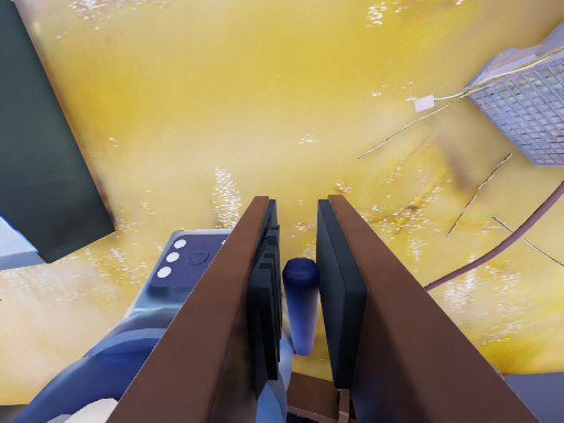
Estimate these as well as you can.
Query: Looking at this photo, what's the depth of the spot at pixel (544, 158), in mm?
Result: ~163 millimetres.
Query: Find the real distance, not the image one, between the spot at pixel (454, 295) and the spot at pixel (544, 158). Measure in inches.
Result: ~5.5 inches.
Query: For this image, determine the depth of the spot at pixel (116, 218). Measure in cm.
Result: ~20.8 centimetres.
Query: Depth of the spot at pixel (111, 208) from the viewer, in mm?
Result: ~205 millimetres.
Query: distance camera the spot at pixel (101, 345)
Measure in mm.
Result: ~92 millimetres.
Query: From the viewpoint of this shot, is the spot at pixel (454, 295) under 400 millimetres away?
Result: Yes.
